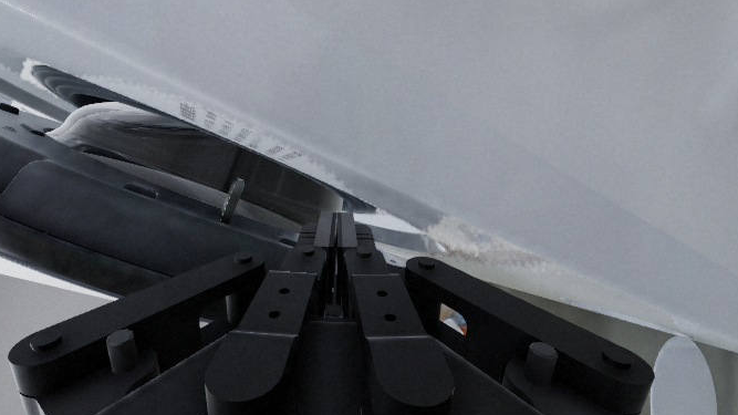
Using the camera on my hand, how far up or down is the washer filter cover at (681, 398) from where I point?

177 mm down

Before grasping, in my camera's picture, do I need to go up or down to point straight at the spot at pixel (671, 341)?

down

How far is the washer filter cover at (681, 398) from me, looking through this camera?

294 mm

Could you estimate how far the spot at pixel (671, 341) is from the camera?

299 mm

